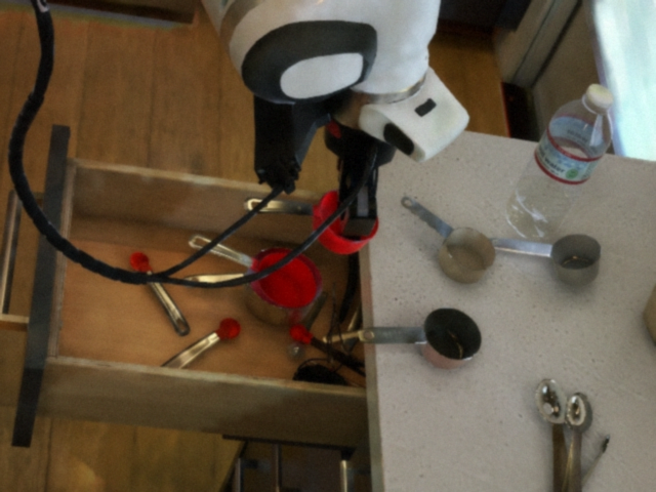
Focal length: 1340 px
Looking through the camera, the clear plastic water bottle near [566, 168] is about 1.4 metres away.
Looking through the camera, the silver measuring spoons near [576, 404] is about 1.3 metres away.
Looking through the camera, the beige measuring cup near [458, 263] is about 1.4 metres away.
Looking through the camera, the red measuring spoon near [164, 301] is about 1.5 metres away.
